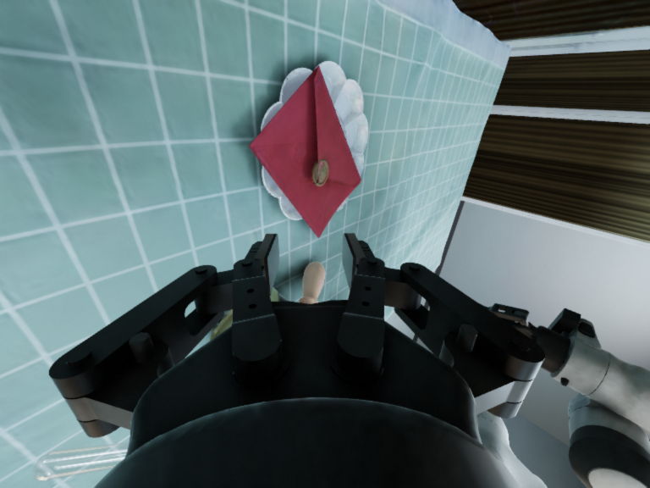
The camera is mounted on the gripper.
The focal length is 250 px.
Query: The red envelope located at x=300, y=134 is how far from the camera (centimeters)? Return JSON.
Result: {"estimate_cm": 26.1}
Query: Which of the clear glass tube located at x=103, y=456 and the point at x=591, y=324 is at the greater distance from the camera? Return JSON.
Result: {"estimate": "point at x=591, y=324"}
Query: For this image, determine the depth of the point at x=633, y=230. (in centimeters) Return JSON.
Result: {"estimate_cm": 109.5}
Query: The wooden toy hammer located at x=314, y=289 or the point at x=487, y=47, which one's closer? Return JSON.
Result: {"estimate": "wooden toy hammer located at x=314, y=289"}
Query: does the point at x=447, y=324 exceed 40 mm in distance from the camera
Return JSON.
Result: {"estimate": true}
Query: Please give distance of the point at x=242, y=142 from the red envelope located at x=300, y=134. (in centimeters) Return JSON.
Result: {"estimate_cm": 6.0}
